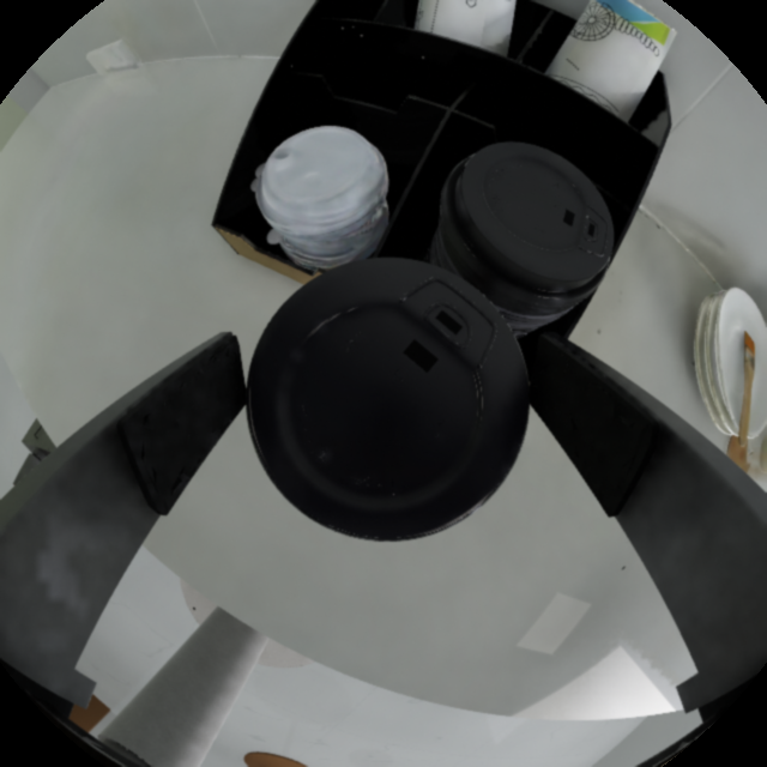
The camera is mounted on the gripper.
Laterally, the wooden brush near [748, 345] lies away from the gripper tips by 398 millimetres right.
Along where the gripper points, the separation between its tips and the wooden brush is 112 millimetres.
